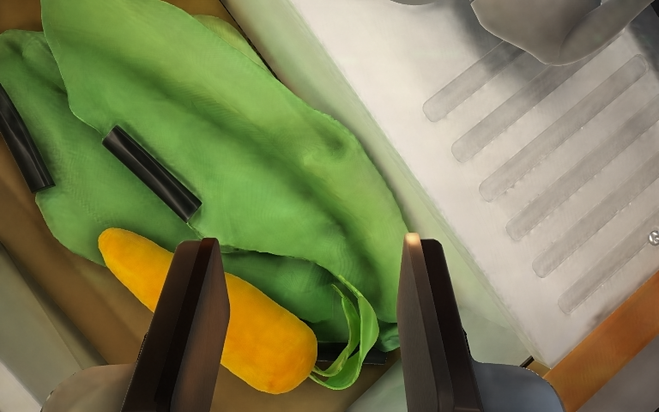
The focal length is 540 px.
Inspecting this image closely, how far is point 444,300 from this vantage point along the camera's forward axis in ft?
0.281

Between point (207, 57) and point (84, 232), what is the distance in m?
0.093

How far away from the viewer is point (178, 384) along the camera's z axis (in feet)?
0.247

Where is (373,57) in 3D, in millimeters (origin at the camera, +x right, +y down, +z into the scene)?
(15, -52, 190)

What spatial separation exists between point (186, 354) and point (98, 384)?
1.3cm

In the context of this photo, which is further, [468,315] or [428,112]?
[468,315]

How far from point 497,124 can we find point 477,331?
108 mm

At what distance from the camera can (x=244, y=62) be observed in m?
0.233

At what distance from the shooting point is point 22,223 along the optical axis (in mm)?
241

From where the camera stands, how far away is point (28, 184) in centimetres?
23.3

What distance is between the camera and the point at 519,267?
205 mm

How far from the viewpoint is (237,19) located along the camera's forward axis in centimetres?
28.2

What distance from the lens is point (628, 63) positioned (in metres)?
0.213

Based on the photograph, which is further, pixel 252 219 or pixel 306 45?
pixel 252 219

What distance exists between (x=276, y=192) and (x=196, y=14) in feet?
0.330

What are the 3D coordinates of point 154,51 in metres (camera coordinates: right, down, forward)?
(-0.071, -0.062, 0.219)

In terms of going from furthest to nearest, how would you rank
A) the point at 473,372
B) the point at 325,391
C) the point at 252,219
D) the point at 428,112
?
1. the point at 325,391
2. the point at 252,219
3. the point at 428,112
4. the point at 473,372

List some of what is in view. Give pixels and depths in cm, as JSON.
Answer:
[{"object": "orange-yellow toy vegetable", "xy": [259, 327], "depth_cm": 22.4}]
